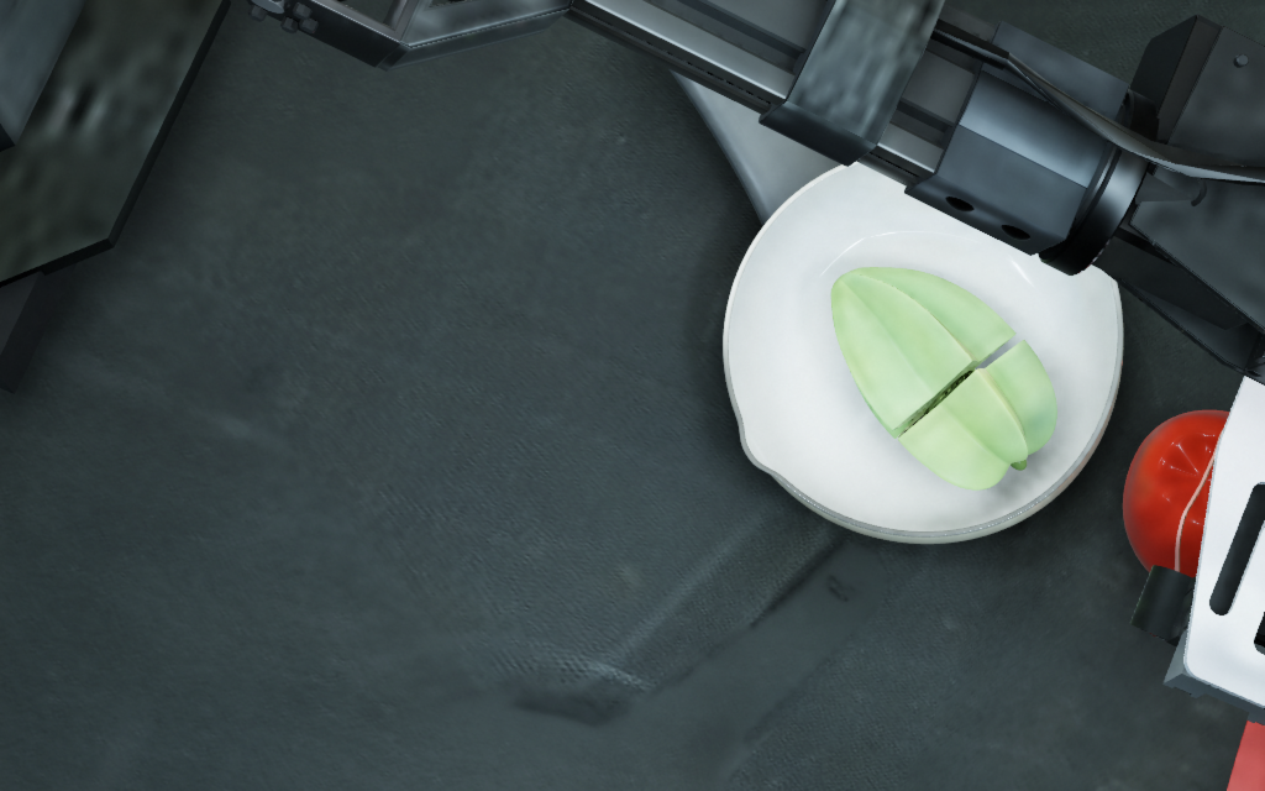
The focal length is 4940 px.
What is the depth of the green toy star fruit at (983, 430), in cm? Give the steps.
Physical size ≈ 4.6 cm
Opposite edges: (939, 475), (1044, 369)
Size in the image = √((1044 − 939)² + (475 − 369)²) = 149 px
Distance from the camera = focal length × physical size ÷ size in the image = 4940 × 4.6 ÷ 149 = 152.5 cm
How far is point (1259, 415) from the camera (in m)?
1.312
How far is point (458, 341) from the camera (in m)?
1.500
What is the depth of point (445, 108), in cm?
152.2
